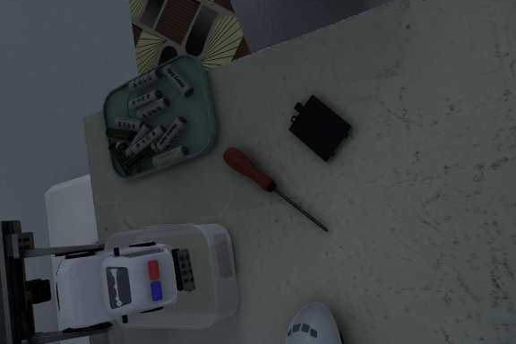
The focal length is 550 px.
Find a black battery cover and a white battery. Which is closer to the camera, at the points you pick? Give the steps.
Black battery cover: at (329, 132), depth ≈ 54.2 cm
White battery: at (176, 125), depth ≈ 65.0 cm
Depths: 54.2 < 65.0
Closer to the camera: black battery cover
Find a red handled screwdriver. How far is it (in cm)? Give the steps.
Pixel: (260, 177)
Opposite edges: (225, 151), (325, 231)
Apparent size = √((325 − 225)² + (231 − 151)²) = 128 px
Actual size ≈ 13.9 cm
Depth = focal length × actual size ÷ apparent size = 550 × 13.9 ÷ 128 = 59.7 cm
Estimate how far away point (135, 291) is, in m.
0.555
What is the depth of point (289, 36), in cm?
111.4
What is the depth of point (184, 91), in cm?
64.2
